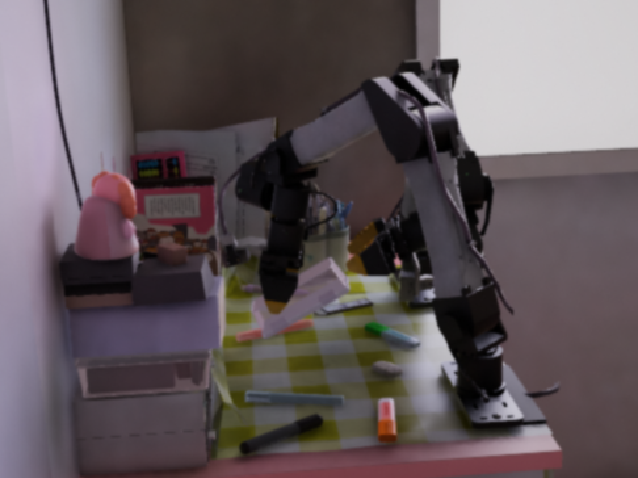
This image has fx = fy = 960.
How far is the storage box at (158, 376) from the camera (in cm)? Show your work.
Actual size: about 15.6 cm
Opposite edges: (80, 383), (209, 373)
Apparent size = sqrt((209 - 80)^2 + (383 - 373)^2) = 129 px
Depth = focal length * actual size / apparent size = 960 * 15.6 / 129 = 116.1 cm
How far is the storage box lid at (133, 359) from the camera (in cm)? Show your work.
Actual size: about 16.3 cm
Opposite edges: (74, 363), (211, 354)
Apparent size = sqrt((211 - 74)^2 + (363 - 354)^2) = 137 px
Depth = focal length * actual size / apparent size = 960 * 16.3 / 137 = 114.2 cm
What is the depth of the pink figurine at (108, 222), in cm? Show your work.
Actual size: about 10.3 cm
Opposite edges: (108, 172), (108, 259)
Apparent size = 259 - 172 = 87 px
Depth = focal length * actual size / apparent size = 960 * 10.3 / 87 = 113.7 cm
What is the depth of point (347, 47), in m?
2.037
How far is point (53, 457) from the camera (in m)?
1.050
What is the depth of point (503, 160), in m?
2.116
